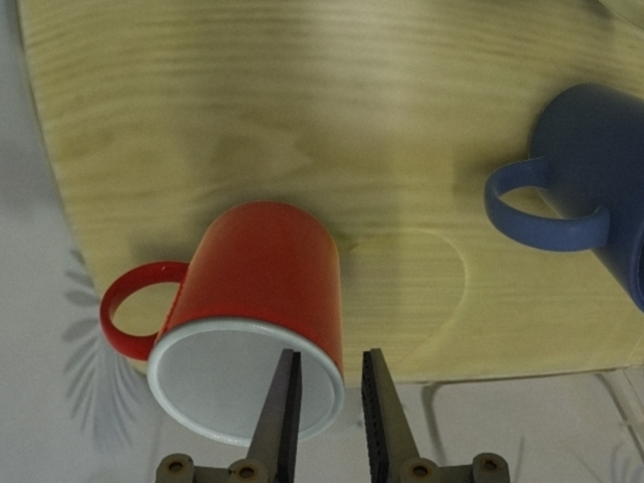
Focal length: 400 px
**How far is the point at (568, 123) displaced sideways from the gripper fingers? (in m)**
right by 0.106

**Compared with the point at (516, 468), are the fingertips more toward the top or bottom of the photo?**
top

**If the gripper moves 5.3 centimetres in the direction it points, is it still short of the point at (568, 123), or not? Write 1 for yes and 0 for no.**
0

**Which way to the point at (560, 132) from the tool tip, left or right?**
right

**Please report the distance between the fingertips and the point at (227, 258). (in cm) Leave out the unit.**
6.4

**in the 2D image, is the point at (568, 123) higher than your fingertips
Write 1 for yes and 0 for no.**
1

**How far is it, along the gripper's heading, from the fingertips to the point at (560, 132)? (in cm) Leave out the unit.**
2.9

